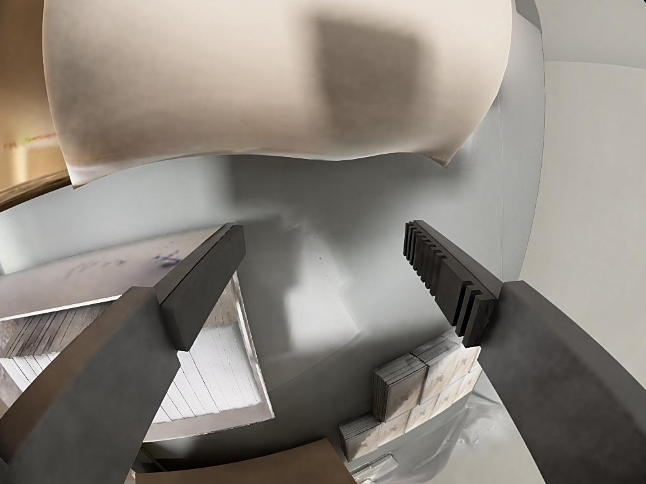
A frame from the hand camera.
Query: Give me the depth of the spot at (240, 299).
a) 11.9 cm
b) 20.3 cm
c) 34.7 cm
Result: a)
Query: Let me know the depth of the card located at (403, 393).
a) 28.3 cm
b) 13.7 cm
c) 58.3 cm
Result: a)
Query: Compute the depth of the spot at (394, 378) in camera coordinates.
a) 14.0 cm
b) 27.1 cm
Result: b)
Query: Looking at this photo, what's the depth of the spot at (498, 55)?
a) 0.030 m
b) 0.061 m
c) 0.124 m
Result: b)
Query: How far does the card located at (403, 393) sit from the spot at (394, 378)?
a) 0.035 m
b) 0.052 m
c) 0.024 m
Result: a)
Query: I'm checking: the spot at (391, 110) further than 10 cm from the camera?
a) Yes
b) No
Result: b)
